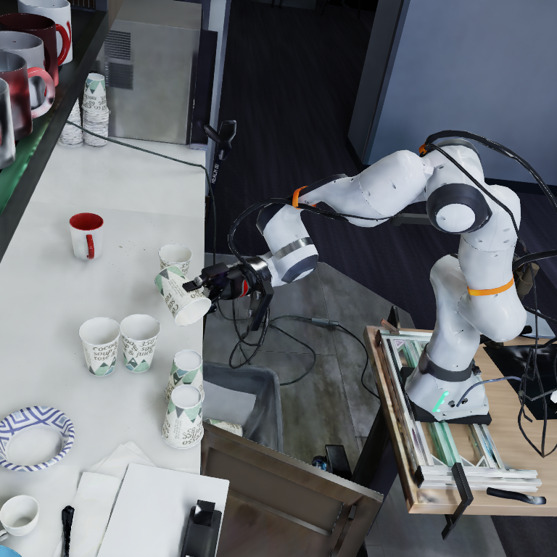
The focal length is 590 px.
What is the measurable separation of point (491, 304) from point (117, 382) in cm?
83.9

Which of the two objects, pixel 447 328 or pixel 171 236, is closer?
pixel 447 328

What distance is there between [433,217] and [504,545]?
1.597 m

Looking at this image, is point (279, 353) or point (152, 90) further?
point (279, 353)

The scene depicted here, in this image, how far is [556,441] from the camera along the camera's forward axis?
156.5 centimetres

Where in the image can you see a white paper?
(93, 513)

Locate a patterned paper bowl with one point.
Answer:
(25,434)

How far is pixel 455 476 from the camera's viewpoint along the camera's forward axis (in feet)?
4.471

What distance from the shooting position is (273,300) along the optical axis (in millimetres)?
3017

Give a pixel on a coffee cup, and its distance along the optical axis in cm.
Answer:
(142, 342), 128.0 cm

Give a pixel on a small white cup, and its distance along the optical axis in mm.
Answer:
[15, 523], 1029 mm

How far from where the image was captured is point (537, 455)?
151.6 centimetres

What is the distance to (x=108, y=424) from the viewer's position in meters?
1.226

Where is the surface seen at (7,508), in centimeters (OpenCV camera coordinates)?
(-46.7, 39.7, 101.3)

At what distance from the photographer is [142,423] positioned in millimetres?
1242

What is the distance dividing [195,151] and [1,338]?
1.162 m

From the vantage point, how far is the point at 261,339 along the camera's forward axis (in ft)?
4.392

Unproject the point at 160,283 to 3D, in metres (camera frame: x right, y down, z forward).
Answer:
(-0.254, 0.010, 1.265)

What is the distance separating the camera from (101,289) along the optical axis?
1555 mm

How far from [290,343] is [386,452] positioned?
119.0 centimetres

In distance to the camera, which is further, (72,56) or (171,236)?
(171,236)
